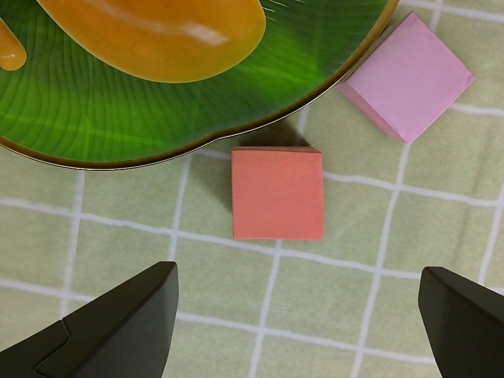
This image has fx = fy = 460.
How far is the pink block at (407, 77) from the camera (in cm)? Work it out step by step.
Physical size ≈ 4.0 cm
Opposite edges: (367, 117), (443, 42)
Apparent size = √((443 − 367)² + (117 − 42)²) = 107 px
Depth = focal length × physical size / apparent size = 460 × 4.0 / 107 = 17.2 cm
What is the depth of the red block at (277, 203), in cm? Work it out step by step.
Physical size ≈ 3.6 cm
Opposite edges: (277, 146), (277, 239)
Apparent size = 239 − 146 = 93 px
Depth = focal length × physical size / apparent size = 460 × 3.6 / 93 = 17.8 cm
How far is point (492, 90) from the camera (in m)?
0.197
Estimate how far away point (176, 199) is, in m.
0.210
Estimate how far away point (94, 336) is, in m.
0.069
